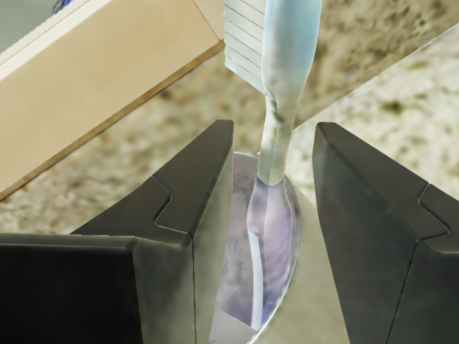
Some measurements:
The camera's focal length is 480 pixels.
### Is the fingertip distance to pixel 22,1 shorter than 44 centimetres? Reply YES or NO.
YES

